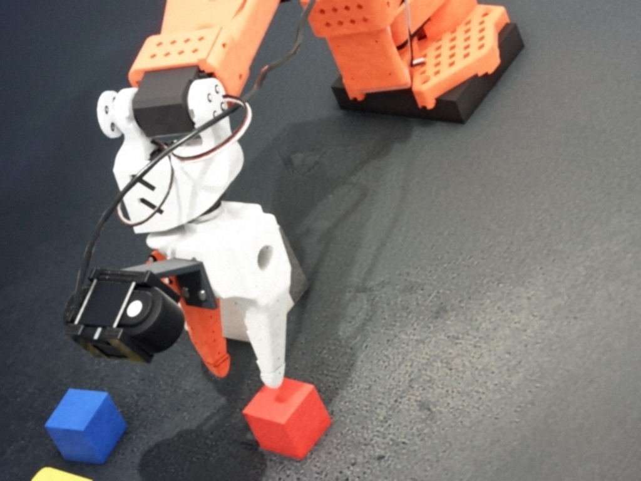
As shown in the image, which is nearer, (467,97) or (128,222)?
(128,222)

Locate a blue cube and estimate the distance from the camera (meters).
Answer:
[87, 438], 1.249 meters

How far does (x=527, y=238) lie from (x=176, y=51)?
0.26m

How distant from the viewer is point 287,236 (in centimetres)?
136.4

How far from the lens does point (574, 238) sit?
1.26 metres

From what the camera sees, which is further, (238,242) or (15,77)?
(15,77)

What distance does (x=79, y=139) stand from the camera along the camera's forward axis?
1.53 m

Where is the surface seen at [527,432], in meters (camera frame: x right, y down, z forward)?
(0.108, 0.101, 1.160)

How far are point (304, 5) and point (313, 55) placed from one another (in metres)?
0.17

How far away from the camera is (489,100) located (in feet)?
4.58

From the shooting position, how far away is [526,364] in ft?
3.94

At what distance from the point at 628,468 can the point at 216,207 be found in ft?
0.82

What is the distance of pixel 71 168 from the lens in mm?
1509

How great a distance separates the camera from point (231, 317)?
1.29m

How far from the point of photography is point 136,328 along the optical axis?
1086mm

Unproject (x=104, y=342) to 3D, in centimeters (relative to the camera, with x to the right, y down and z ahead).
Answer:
(-10.7, 5.1, 109.6)

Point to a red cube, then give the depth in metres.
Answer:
(282, 409), 1.197 metres

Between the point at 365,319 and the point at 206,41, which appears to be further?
the point at 365,319

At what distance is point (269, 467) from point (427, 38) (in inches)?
13.36
